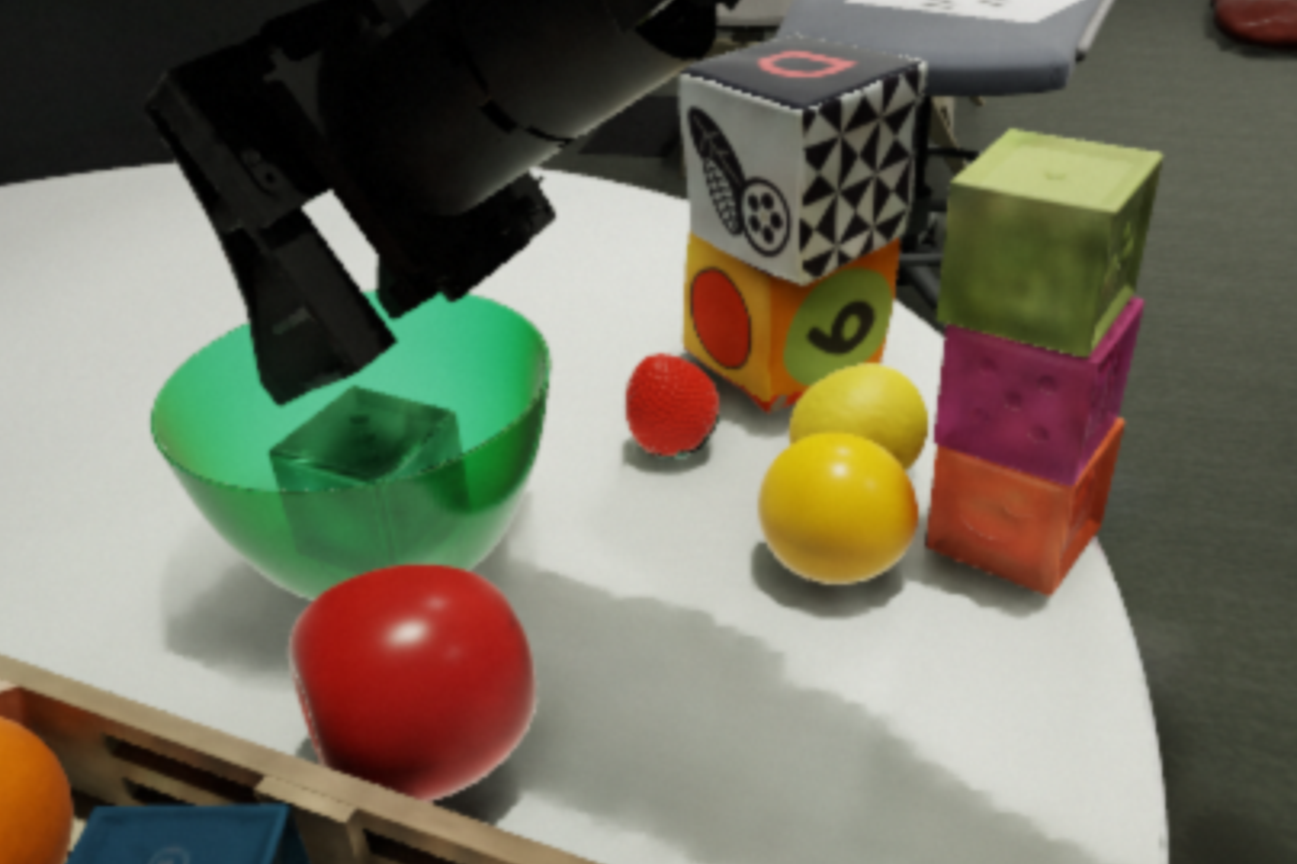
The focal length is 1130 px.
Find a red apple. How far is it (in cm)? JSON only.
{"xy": [441, 698], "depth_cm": 32.8}
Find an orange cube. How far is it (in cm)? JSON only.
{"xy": [1032, 528], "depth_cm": 42.8}
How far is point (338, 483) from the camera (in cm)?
44.0
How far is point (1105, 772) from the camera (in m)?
0.366
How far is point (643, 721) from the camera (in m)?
0.394
